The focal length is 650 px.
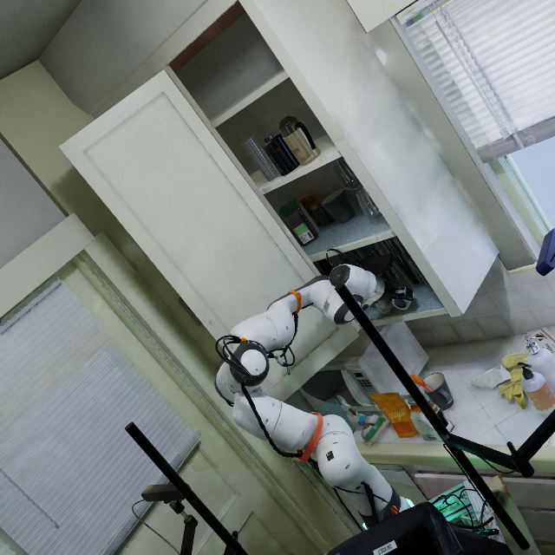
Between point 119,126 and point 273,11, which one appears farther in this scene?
point 119,126

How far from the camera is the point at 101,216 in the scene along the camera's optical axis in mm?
2288

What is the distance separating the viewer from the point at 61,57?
2174 mm

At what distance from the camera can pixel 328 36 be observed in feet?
5.89

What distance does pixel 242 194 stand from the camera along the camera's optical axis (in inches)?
81.50

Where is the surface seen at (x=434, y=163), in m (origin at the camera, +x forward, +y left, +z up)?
(1.992, -0.484, 0.350)

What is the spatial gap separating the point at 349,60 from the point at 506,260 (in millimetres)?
836

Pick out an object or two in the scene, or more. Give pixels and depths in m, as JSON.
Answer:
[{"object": "open cabinet door", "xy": [206, 213], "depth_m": 2.052}, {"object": "orange bag", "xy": [394, 403], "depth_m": 2.167}]

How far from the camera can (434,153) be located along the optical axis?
2.00m

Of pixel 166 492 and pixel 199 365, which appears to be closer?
pixel 166 492

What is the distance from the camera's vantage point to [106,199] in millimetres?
1951

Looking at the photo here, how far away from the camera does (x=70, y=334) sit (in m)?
2.21

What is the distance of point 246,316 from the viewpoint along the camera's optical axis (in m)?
2.13

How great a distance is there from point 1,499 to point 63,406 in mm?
333

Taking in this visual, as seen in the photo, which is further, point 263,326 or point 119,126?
point 119,126

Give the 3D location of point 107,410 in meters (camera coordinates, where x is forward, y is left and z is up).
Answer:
(2.235, 0.587, -0.459)

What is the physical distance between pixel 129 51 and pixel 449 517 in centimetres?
164.7

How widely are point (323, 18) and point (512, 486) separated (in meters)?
1.45
